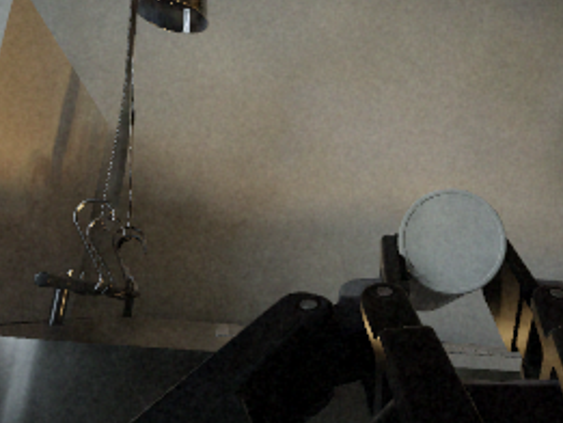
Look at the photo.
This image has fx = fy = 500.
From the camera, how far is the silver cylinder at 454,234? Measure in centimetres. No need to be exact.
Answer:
14
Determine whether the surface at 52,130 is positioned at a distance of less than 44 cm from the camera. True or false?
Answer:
False.
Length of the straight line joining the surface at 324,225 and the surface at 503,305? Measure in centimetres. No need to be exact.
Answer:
63
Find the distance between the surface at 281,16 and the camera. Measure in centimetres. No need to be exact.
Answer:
83
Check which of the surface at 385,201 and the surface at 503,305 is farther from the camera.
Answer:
surface at 385,201
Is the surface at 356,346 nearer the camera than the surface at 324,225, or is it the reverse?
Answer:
surface at 356,346
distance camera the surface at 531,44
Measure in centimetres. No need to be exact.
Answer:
88
